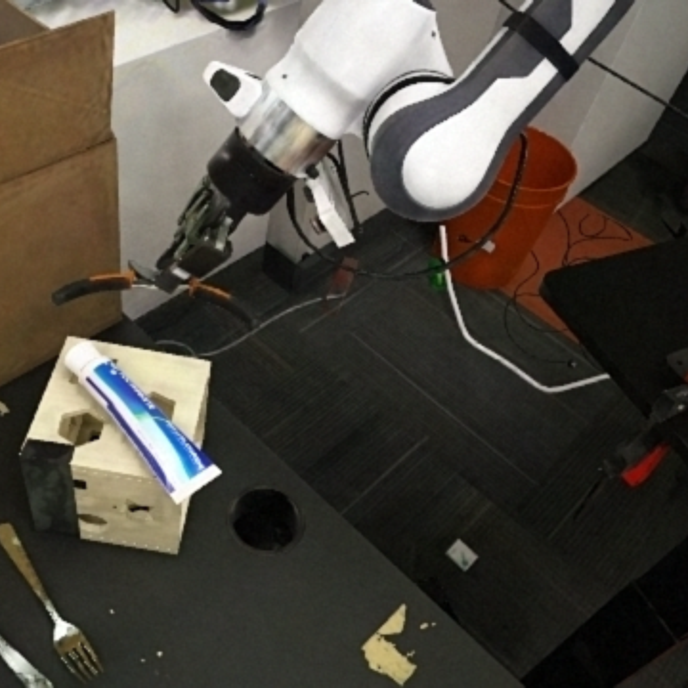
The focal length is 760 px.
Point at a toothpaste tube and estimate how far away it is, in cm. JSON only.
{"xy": [119, 394], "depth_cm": 66.4}
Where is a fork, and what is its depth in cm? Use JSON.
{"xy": [62, 635], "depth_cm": 68.9}
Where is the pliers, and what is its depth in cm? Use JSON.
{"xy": [111, 281], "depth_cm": 75.2}
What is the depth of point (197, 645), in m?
0.70
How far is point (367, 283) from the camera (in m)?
2.14
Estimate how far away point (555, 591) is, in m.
1.60
